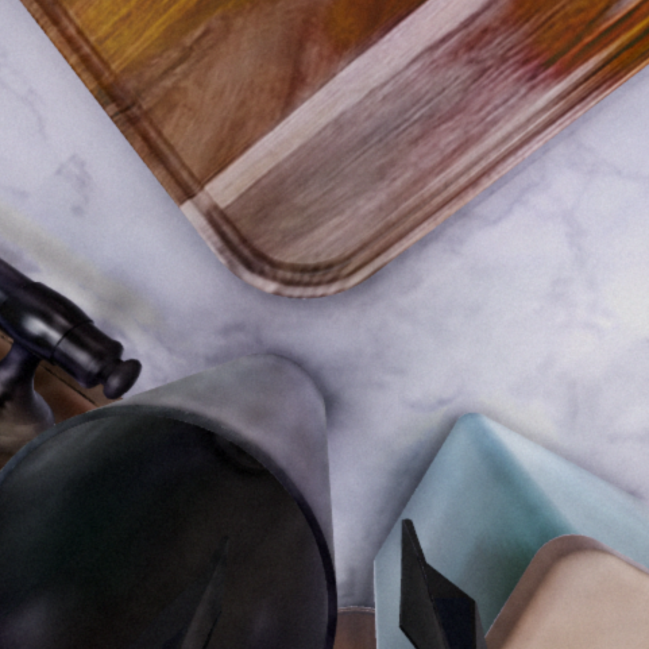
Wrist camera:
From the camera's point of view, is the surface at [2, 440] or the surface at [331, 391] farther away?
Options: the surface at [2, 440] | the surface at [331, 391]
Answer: the surface at [331, 391]
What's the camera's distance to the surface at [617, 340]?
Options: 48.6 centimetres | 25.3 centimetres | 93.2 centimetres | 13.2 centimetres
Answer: 25.3 centimetres
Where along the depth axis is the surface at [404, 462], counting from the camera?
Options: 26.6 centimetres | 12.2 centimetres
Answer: 26.6 centimetres
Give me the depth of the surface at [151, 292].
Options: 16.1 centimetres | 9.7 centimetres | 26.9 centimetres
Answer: 26.9 centimetres
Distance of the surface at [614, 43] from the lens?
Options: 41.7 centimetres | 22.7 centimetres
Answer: 22.7 centimetres
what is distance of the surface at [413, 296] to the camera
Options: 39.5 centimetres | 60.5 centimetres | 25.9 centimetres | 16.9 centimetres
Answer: 25.9 centimetres
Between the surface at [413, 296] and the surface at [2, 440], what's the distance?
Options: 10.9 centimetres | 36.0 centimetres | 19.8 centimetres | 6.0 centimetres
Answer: 19.8 centimetres
